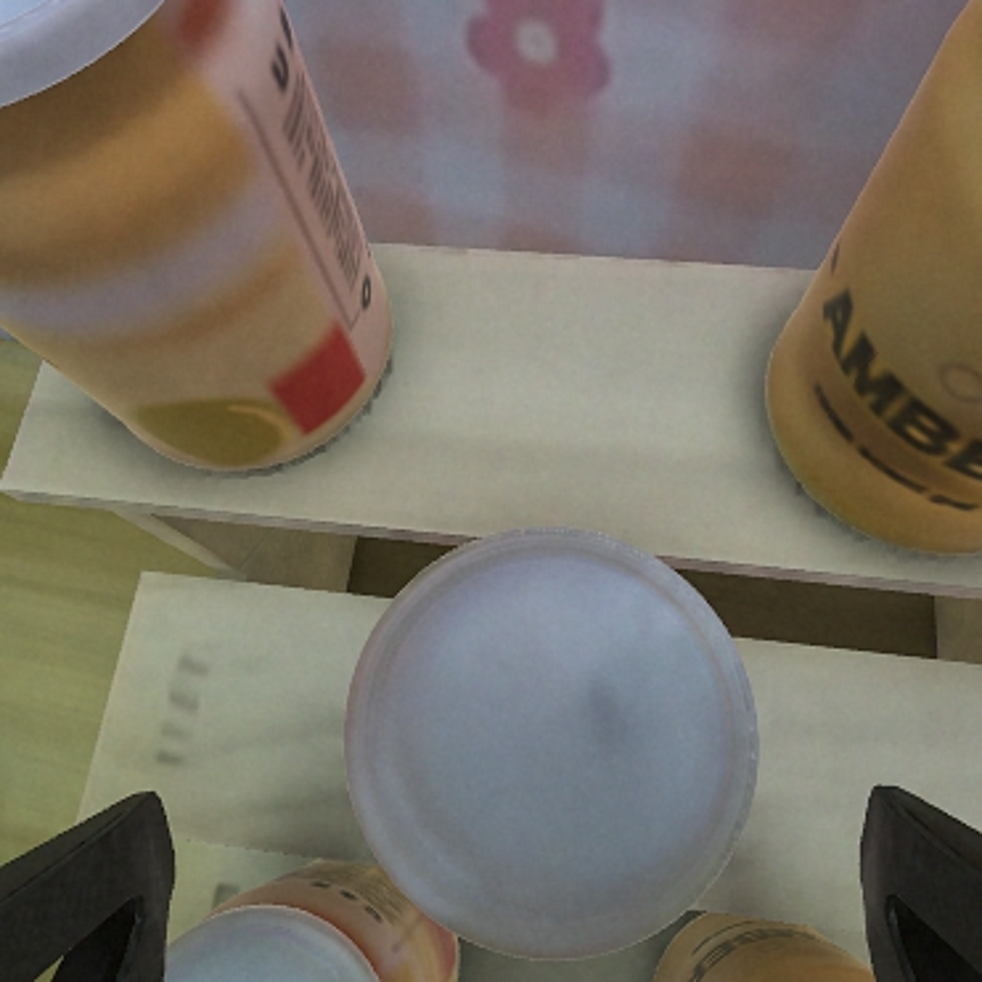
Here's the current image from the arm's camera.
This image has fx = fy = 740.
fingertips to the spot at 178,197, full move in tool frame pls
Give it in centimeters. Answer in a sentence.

The hand-frame displacement from the fingertips to the spot at 178,197 is 4.0 cm to the left, 7.6 cm up and 2.4 cm forward.

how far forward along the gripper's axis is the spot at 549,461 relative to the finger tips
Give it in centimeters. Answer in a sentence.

Along the gripper's pointing direction, the spot at 549,461 lies ahead of the fingertips by 7.4 cm.

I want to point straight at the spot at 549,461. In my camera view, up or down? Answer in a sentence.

In the wrist camera image, pointing straight at the spot at 549,461 requires the gripper to move up.

